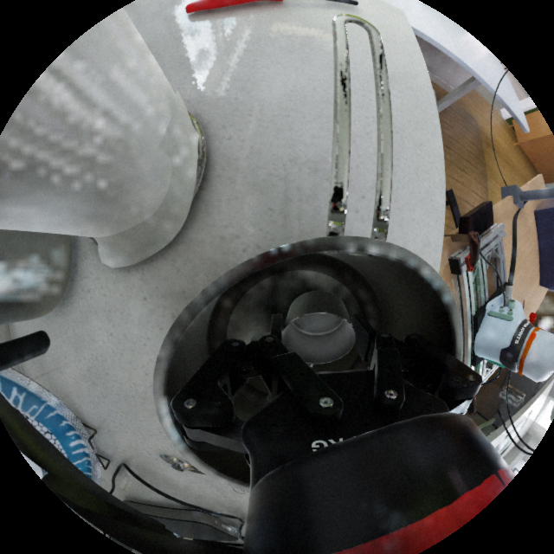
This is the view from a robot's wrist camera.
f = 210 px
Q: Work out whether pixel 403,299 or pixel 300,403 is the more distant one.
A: pixel 403,299
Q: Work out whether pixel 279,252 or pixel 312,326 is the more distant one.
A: pixel 312,326
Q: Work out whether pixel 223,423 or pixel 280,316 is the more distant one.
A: pixel 280,316
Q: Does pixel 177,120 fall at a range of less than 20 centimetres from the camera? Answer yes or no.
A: yes
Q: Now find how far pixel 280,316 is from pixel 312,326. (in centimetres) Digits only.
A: 4.0
